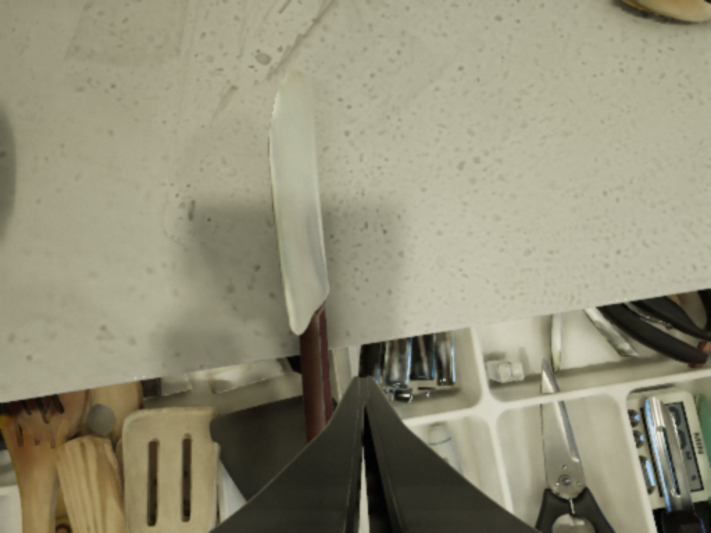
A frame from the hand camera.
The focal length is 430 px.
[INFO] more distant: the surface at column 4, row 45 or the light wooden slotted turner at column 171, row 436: the light wooden slotted turner at column 171, row 436
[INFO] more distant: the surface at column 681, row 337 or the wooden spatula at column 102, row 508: the surface at column 681, row 337
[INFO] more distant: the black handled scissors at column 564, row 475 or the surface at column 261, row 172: the black handled scissors at column 564, row 475
